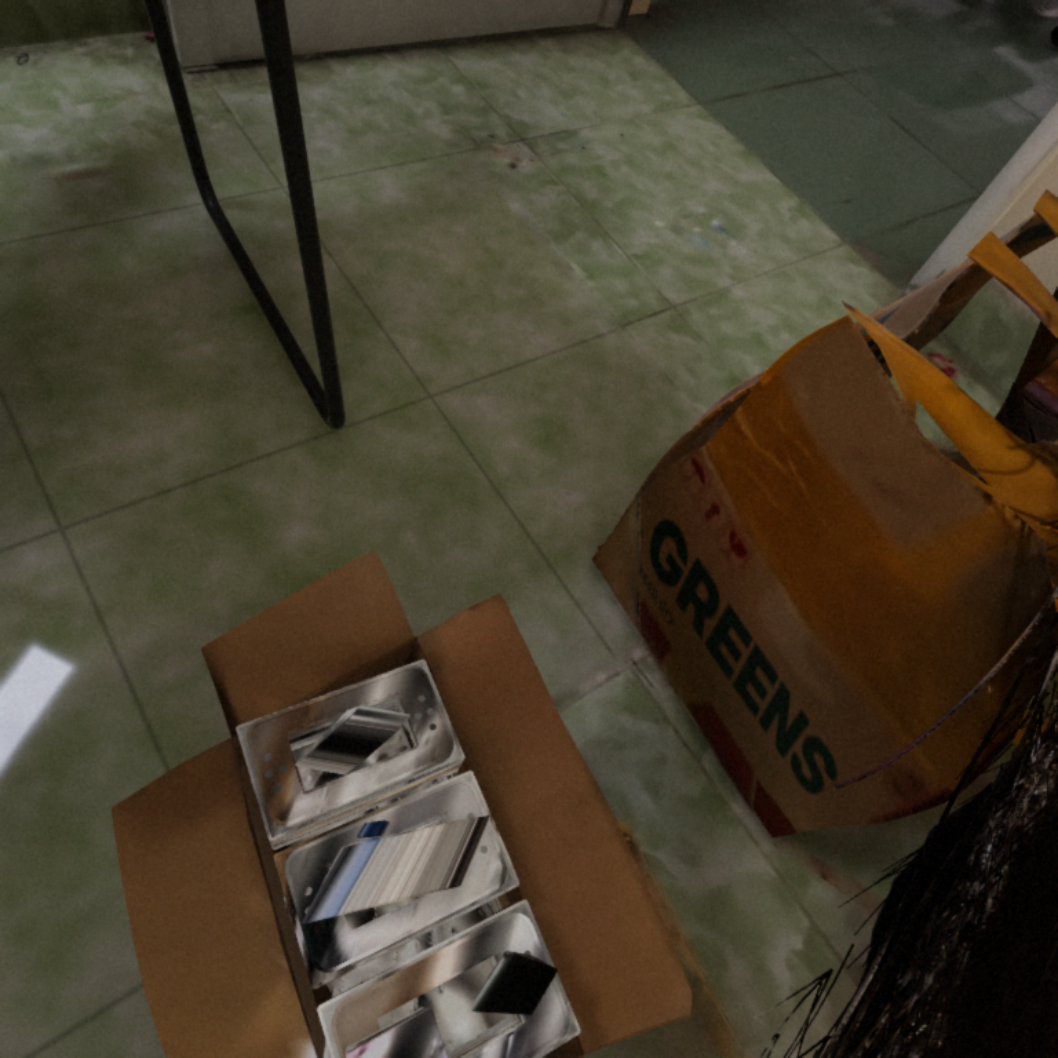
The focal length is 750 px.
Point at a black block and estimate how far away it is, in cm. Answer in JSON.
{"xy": [506, 992], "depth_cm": 38.0}
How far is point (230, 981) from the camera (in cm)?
41.0
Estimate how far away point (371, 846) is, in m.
0.41
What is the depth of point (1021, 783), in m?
0.35
